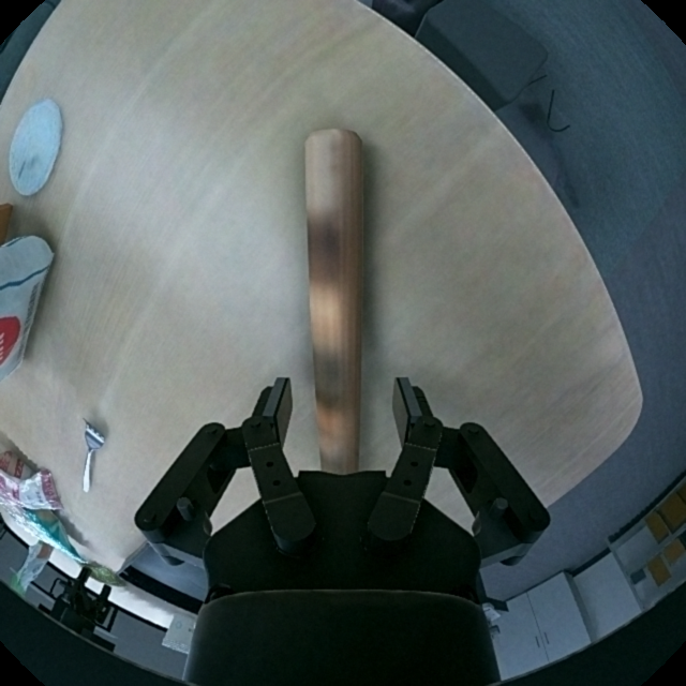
### In terms of depth, which comes first from the camera: the wooden rolling pin at (332, 356) or the silver fork at (94, 440)?
wooden rolling pin

### Work out how far the round disc at (42, 167) is from the camera's viewpoint. [mm] Number only.
124

### Depth reading at pixel (49, 211), in mm? Number only.
141

### Depth order question: does pixel (488, 51) come after pixel (431, 219) going away from the camera?
yes

### Depth to pixel (436, 568), please. [mm] Number only.
67

### how far the wooden rolling pin at (332, 356) from pixel (552, 294)
[mm] Number only.
147

### Could you estimate how far pixel (185, 361) is from the camera, in mm? Number only.
191

### Does pixel (170, 409) lie farther from the camera than pixel (552, 294)?
yes

